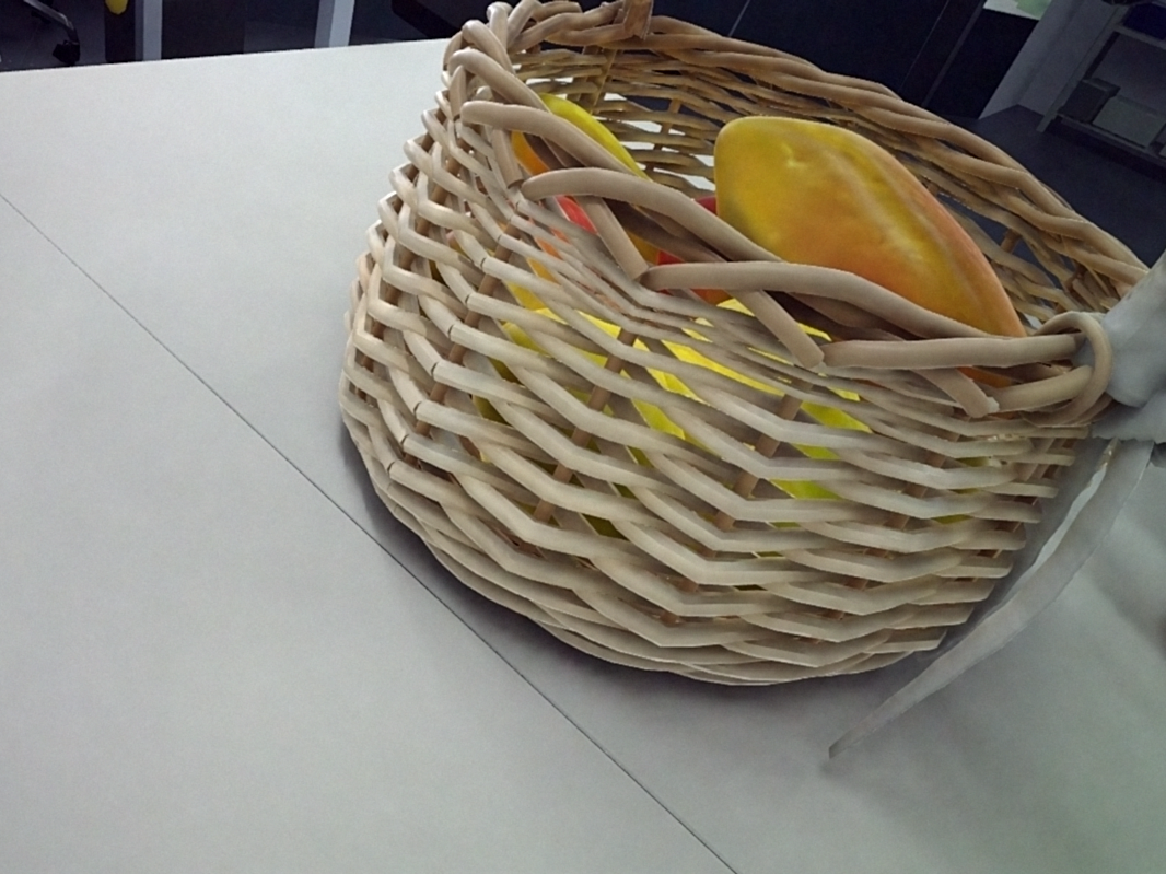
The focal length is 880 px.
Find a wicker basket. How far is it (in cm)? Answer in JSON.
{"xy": [1064, 387], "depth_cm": 16.2}
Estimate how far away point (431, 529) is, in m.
0.219
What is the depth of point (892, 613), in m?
0.204
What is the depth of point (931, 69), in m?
1.278
